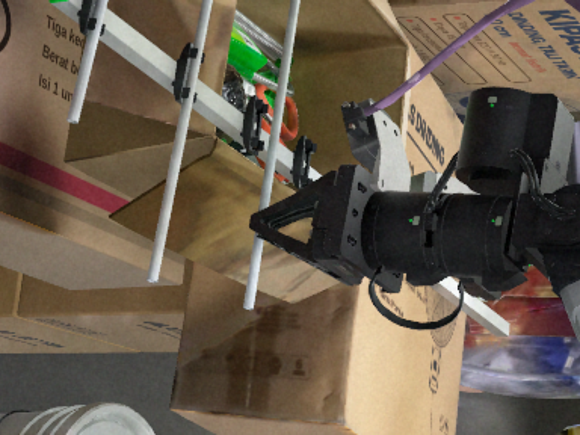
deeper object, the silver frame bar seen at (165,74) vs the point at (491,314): the point at (491,314)
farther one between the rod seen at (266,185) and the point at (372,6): the point at (372,6)
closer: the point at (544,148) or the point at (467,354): the point at (544,148)
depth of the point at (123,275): 1.41 metres
